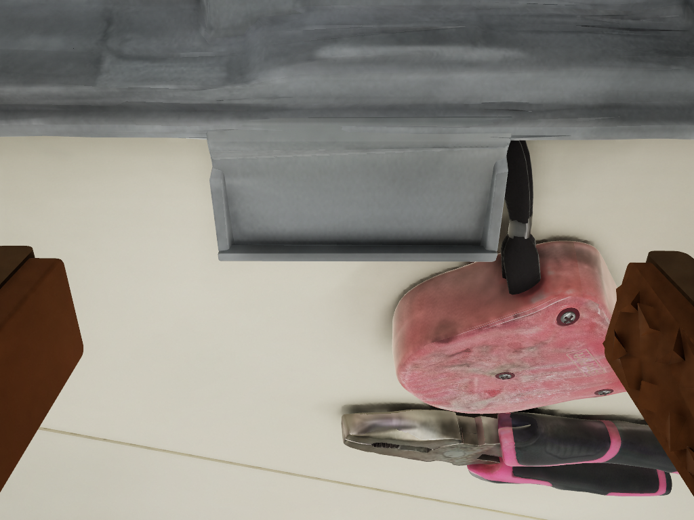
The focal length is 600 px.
what is distance of the spot at 80,142 to the camera
Use centimeters. Tell me briefly. -> 10.9 centimeters or so.
distance camera the spot at 239,38
Use centimeters. Tell me briefly. -> Depth: 7.7 centimeters.
Would you say the spot at 76,265 lies more than 28 centimeters from where the camera is? (Y/N) -> N.
Tell me the distance from the viewpoint to the spot at 607,138. Use centimeters. Answer in a sentence. -> The spot at 607,138 sits about 7.6 centimeters away.
From where the camera sits, does the spot at 392,88 lie nearer than the spot at 608,194? (Y/N) -> Y.
Estimate the camera's range to the spot at 58,430. Use centimeters. Answer in a sentence. -> Its depth is about 23.8 centimeters.
What is the true 3D distance from the spot at 80,142 to the spot at 607,138? Use centimeters. Tell me briefly. -> Best guess: 8.8 centimeters.
